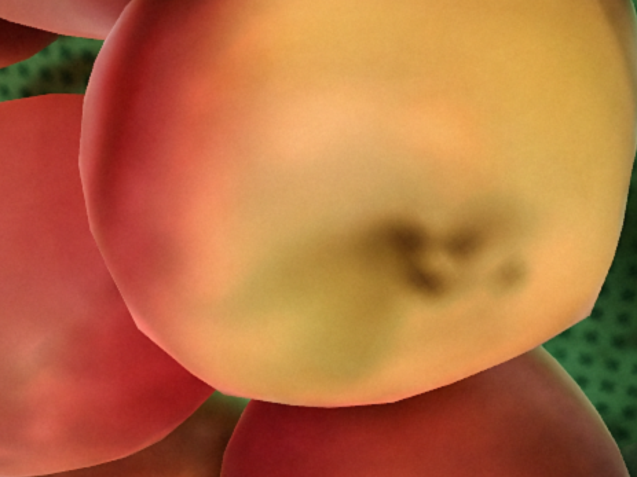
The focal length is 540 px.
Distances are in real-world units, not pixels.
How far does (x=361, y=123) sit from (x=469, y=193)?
0.043 feet

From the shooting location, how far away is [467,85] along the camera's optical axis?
0.159ft

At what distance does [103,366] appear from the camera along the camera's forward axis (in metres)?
0.10

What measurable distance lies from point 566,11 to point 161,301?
0.174 feet

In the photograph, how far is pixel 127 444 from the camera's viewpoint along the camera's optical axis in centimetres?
10.9

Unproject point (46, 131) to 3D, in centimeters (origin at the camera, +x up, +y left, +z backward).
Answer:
(2.0, 4.5, -10.1)

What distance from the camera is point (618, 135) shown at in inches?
2.27

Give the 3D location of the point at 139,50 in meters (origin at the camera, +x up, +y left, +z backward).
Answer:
(0.020, 0.017, -0.057)

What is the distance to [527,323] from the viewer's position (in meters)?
0.06

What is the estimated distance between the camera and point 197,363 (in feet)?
0.22

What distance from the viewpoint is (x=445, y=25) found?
4.8 cm

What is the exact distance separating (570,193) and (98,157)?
0.05 metres

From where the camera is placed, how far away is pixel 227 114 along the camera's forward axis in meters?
0.05

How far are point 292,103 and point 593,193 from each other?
0.04m

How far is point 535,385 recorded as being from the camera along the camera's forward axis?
88 mm

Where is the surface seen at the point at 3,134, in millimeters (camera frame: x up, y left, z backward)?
(19, 51, -101)
